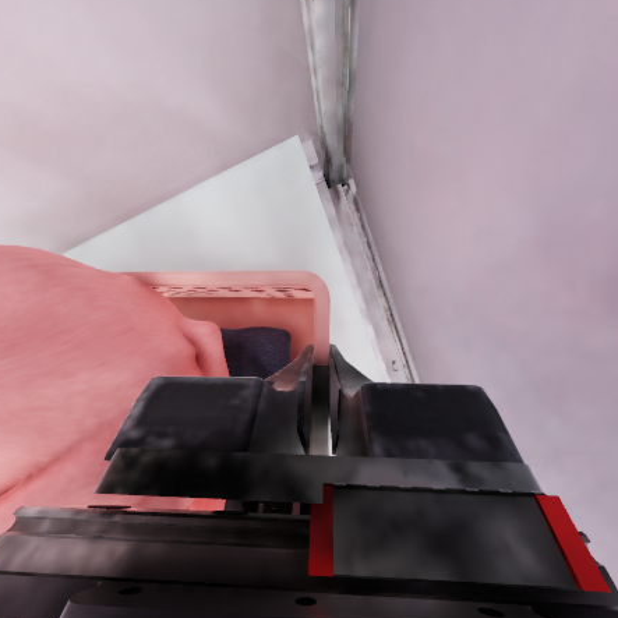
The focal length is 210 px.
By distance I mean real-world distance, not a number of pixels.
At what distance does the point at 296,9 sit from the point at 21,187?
0.234 meters

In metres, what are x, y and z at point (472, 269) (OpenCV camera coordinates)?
(0.070, -0.015, 0.086)

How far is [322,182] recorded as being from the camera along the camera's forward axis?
8.93 inches

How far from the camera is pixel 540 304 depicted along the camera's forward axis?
2.35 inches

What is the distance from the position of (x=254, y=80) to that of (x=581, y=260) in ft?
0.693

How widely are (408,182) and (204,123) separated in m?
0.165

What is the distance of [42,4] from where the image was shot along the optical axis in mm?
109

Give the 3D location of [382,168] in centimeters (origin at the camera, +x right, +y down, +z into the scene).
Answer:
(5.3, -9.4, 15.0)

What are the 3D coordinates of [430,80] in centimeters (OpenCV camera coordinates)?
(4.5, -8.1, 8.1)

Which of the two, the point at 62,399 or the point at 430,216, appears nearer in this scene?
the point at 62,399

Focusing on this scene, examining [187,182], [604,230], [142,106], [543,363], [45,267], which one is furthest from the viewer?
[187,182]

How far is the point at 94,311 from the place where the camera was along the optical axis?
0.091m

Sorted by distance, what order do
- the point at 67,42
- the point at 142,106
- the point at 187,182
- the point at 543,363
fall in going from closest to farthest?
the point at 543,363, the point at 67,42, the point at 142,106, the point at 187,182

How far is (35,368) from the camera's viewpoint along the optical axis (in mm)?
67

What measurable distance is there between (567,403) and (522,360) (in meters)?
0.017

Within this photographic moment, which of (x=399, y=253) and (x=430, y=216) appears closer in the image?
(x=430, y=216)

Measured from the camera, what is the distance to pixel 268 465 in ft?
0.084

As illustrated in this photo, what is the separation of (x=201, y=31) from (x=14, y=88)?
104 mm

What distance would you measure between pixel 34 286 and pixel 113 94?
0.138 m

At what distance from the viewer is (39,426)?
0.063m

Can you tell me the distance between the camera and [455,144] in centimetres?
7.7

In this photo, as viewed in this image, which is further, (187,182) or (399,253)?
(187,182)

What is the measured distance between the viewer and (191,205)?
0.231 metres
